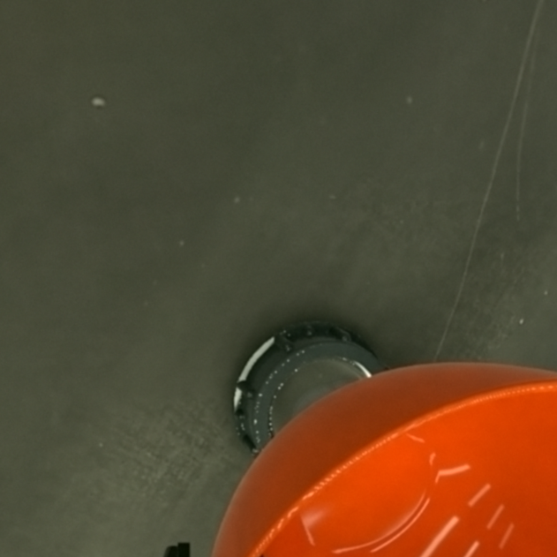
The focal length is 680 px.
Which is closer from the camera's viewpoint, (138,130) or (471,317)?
(138,130)

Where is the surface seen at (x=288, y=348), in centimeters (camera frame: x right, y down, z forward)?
(0.4, 2.8, 26.5)

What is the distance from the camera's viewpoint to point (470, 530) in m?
0.182

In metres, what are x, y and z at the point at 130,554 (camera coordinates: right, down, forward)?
(-0.063, 0.118, 0.276)

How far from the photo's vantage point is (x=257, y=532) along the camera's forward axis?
0.106m

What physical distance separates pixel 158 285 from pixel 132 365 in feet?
0.111

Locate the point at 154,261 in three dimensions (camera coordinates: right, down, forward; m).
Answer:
(-0.049, -0.006, 0.268)

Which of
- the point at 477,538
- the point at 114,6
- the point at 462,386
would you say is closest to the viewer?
the point at 462,386

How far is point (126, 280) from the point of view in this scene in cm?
26.5

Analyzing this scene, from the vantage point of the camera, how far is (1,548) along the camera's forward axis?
26.1 cm

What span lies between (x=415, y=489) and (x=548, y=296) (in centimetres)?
16.5

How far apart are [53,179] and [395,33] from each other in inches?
5.78

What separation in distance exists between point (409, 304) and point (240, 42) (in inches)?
5.00

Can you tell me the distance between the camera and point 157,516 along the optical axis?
277mm

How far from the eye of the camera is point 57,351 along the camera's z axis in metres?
0.261

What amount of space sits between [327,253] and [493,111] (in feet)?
0.302

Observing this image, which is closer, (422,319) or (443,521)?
(443,521)

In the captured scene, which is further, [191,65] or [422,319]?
[422,319]

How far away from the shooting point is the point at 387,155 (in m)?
0.289

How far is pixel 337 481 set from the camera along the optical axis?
0.568 feet

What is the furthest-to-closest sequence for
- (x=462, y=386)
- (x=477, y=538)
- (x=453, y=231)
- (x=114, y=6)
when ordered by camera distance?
(x=453, y=231)
(x=114, y=6)
(x=477, y=538)
(x=462, y=386)

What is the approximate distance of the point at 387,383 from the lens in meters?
0.127

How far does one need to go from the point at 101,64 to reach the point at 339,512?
182 millimetres
